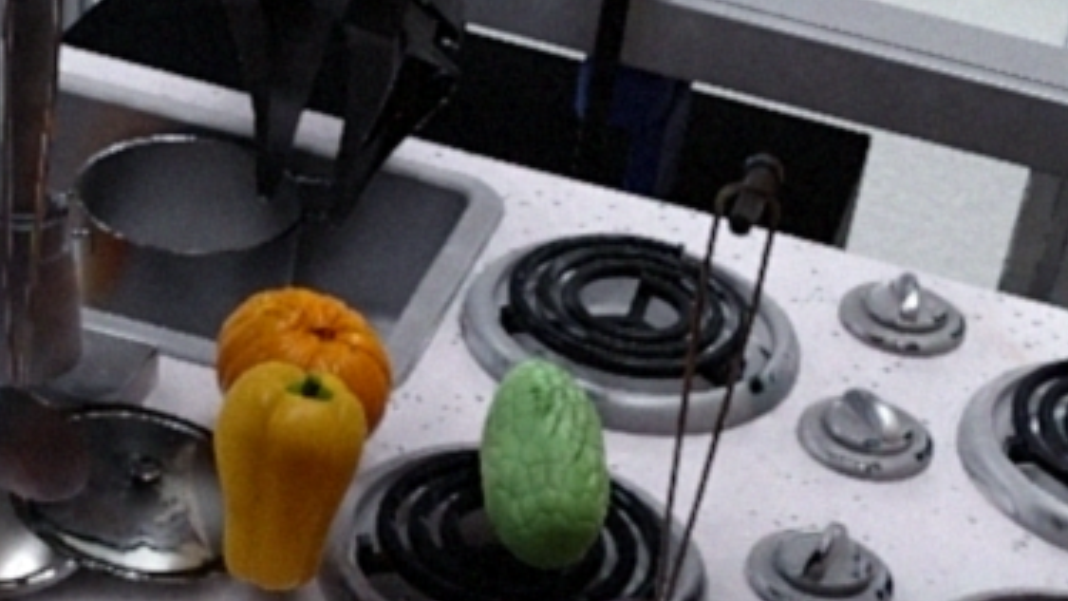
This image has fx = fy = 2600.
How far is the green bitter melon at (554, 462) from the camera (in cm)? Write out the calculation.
Actual span ≈ 4.1 cm
Edges: (481, 470), (606, 458)
Apparent span = sqrt((606 - 481)^2 + (470 - 458)^2) = 126 px
Depth = focal length * actual span / apparent span = 2600 * 4.1 / 126 = 84.6 cm
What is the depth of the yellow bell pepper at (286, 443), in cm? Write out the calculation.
Actual span ≈ 7.1 cm
Edges: (242, 577), (311, 370)
Apparent span = sqrt((311 - 242)^2 + (577 - 370)^2) = 218 px
Depth = focal length * actual span / apparent span = 2600 * 7.1 / 218 = 84.7 cm
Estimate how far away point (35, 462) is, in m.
0.785
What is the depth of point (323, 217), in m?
1.074
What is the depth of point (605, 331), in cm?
98.7
